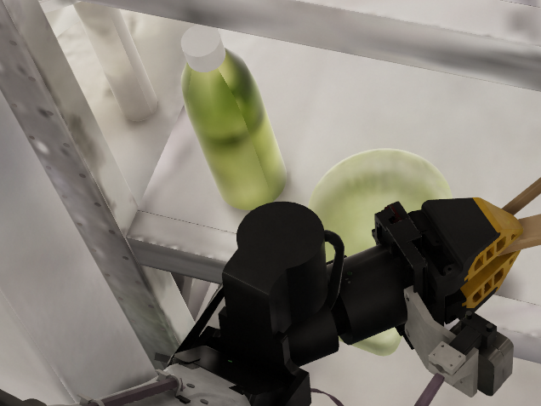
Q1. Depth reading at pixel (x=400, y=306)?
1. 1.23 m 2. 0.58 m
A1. 1. 1.23 m

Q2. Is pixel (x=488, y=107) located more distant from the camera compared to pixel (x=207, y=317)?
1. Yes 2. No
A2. 1. Yes

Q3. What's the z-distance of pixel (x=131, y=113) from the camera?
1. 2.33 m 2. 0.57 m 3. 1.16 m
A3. 1. 2.33 m

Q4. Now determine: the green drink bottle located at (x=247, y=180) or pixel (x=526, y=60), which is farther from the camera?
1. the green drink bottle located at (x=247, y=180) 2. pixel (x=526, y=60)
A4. 1. the green drink bottle located at (x=247, y=180)

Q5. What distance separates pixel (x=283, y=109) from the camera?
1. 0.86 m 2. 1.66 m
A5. 2. 1.66 m

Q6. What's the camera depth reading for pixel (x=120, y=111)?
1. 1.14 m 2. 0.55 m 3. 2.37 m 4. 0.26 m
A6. 3. 2.37 m

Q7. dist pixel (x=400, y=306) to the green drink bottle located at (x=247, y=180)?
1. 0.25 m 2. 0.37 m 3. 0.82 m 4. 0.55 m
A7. 2. 0.37 m

